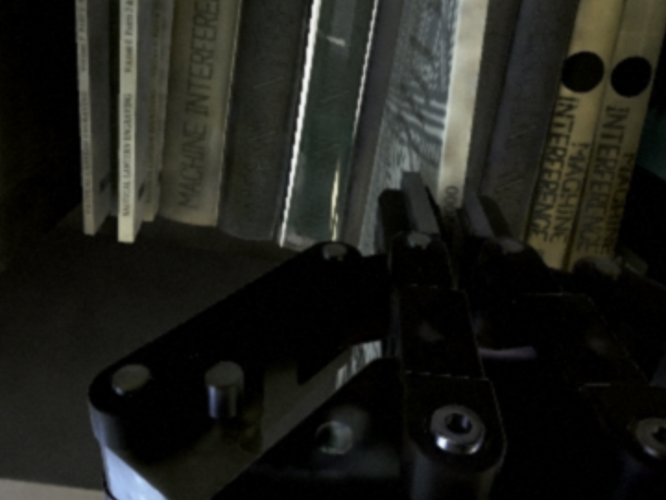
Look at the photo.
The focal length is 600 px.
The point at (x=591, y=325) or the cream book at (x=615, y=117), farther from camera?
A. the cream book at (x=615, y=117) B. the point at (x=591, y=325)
A.
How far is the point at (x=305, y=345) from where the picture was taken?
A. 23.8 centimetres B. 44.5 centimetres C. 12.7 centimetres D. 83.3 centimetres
C.
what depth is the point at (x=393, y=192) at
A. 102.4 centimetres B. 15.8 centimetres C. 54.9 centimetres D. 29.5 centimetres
B.
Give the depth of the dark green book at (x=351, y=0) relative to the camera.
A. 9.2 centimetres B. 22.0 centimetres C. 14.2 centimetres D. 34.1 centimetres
D.
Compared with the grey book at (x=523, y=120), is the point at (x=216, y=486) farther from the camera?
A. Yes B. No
B.
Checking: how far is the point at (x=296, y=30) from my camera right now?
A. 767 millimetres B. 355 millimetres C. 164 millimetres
B.
